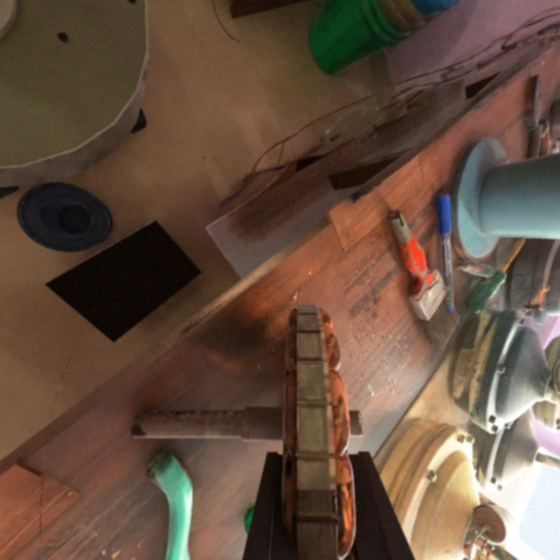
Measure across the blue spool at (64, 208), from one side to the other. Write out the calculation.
Real span ≈ 15.2 cm
Edge pixels: (64, 183), (64, 252)
Apparent span = 252 − 183 = 69 px
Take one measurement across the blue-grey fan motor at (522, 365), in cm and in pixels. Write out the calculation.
Real span ≈ 12.7 cm
Edge pixels: (510, 308), (531, 405)
Apparent span = √((531 − 510)² + (405 − 308)²) = 99 px
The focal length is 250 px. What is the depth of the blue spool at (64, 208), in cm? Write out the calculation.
Depth = focal length × real span / apparent span = 250 × 15.2 / 69 = 55.1 cm
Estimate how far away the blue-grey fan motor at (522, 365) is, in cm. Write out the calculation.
Depth = focal length × real span / apparent span = 250 × 12.7 / 99 = 32.1 cm
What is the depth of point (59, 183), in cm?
53.6
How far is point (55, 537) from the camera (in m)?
0.13
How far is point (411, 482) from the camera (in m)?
0.26
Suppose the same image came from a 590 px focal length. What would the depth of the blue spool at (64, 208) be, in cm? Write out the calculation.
Depth = focal length × real span / apparent span = 590 × 15.2 / 69 = 130.0 cm
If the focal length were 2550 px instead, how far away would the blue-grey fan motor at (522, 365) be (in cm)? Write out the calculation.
Depth = focal length × real span / apparent span = 2550 × 12.7 / 99 = 327.1 cm
